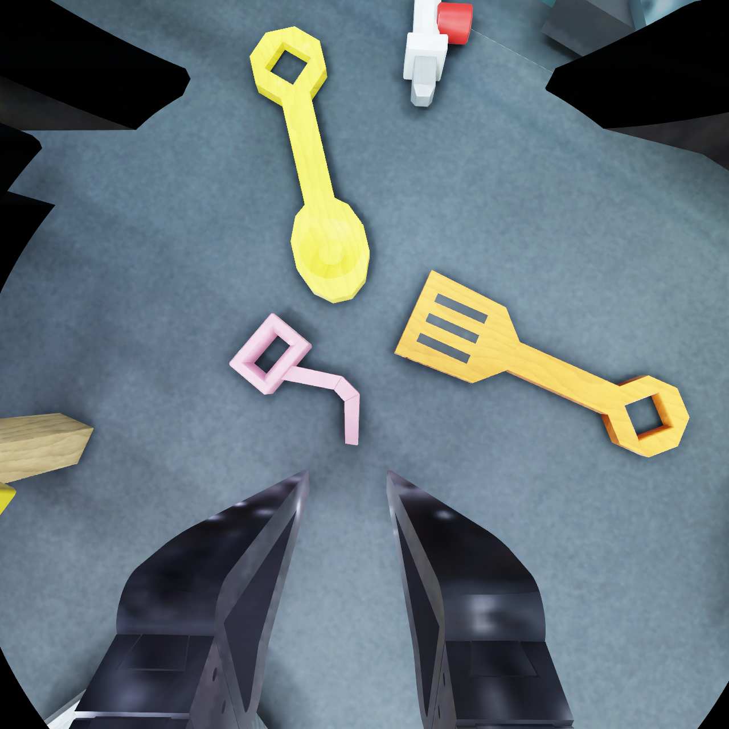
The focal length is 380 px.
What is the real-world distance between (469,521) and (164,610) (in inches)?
2.83

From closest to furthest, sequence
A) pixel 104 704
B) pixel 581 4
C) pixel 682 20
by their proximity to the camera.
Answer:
pixel 682 20, pixel 104 704, pixel 581 4

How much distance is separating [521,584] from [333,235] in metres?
0.153

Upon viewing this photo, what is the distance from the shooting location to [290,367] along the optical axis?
0.169m

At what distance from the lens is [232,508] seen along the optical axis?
0.109 m

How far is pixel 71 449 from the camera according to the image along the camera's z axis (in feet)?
0.557

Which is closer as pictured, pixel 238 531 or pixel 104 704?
pixel 104 704

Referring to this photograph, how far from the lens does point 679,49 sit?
1.2 cm

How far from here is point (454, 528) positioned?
9.8 centimetres

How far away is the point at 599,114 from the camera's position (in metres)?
0.014

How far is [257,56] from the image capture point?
7.15 inches

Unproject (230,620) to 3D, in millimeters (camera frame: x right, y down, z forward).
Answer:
(-37, 70, 105)

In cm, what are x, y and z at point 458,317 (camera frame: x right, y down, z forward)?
(4.3, -2.1, 17.5)

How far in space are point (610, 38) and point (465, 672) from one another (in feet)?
0.754

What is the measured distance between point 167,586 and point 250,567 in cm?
2.0

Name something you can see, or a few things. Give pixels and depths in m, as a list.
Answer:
- spoon (319, 241): 0.179 m
- tap (453, 25): 0.175 m
- hook (245, 369): 0.168 m
- turner (454, 326): 0.175 m

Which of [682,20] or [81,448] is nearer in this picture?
[682,20]

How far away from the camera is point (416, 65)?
0.173 m
